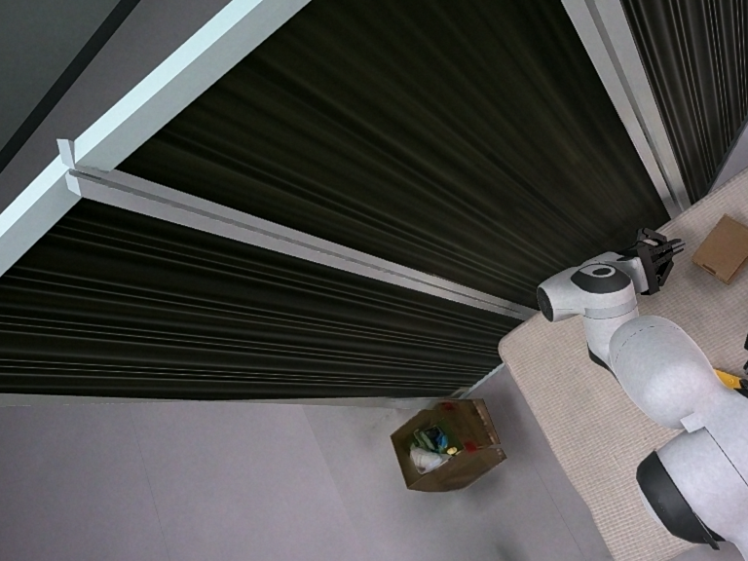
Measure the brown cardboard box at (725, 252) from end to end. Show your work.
Real size ≈ 11.9 cm
Edges: (710, 274), (746, 225)
Size in the image = sqrt((746 - 710)^2 + (274 - 225)^2) = 61 px
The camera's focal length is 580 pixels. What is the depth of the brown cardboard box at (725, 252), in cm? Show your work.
Depth = focal length * real size / size in the image = 580 * 11.9 / 61 = 113.1 cm
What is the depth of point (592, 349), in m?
1.034
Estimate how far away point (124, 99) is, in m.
0.522
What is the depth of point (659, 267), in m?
1.185
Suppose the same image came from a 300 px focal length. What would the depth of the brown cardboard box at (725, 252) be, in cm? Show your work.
Depth = focal length * real size / size in the image = 300 * 11.9 / 61 = 58.5 cm
